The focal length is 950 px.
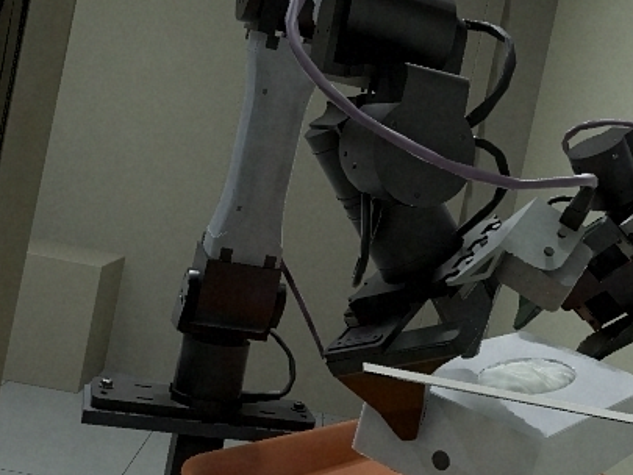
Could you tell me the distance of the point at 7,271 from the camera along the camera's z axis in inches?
16.33

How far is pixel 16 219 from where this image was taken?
1.352ft

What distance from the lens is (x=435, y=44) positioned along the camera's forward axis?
1.816 ft

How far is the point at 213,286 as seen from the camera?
32.28 inches

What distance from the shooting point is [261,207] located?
81.6 centimetres

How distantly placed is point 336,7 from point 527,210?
159 millimetres

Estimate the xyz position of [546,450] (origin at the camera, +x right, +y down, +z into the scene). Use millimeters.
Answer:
(143, 132, 585)

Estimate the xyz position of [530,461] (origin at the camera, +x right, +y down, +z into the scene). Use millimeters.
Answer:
(130, 136, 574)

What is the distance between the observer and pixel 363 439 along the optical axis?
2.113 feet

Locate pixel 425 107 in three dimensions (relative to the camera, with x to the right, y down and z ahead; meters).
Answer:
(0.056, -0.066, 0.481)

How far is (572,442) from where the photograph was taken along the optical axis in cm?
62.6

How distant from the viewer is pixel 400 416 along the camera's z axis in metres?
0.60

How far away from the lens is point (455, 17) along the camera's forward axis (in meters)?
0.56
